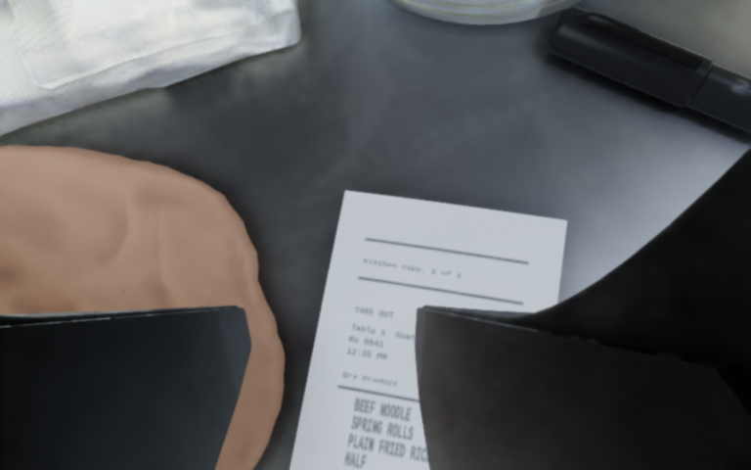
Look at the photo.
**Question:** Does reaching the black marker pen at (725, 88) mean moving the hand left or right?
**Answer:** Right

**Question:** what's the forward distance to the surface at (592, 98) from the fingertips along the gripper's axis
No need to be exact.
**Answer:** 11 cm

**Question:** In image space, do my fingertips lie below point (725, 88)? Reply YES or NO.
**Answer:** YES

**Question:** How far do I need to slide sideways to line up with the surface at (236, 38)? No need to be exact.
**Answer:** 4 cm to the left

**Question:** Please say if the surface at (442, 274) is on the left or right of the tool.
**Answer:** Right

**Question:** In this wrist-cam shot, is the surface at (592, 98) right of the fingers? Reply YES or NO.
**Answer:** YES

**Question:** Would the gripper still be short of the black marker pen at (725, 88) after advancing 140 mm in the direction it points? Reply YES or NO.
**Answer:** NO

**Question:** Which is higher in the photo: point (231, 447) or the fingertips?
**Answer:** The fingertips

